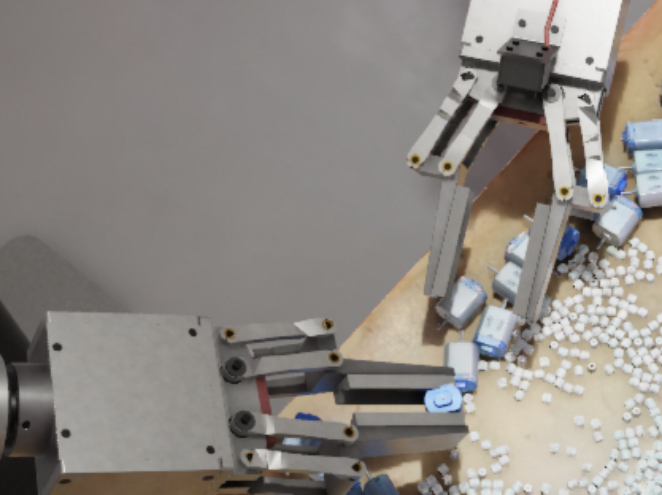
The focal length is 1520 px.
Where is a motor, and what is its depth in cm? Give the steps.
Location: (470, 292)
Opposite edges: (436, 329), (478, 284)
Size in pixels = √((478 - 436)² + (329 - 284)²) = 62 px
Actual size ≈ 3.5 cm
Distance from the camera = focal length · actual size / size in pixels = 1520 · 3.5 / 62 = 85.8 cm
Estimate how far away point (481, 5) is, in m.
0.83
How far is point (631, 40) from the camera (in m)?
0.96
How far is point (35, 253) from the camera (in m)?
1.75
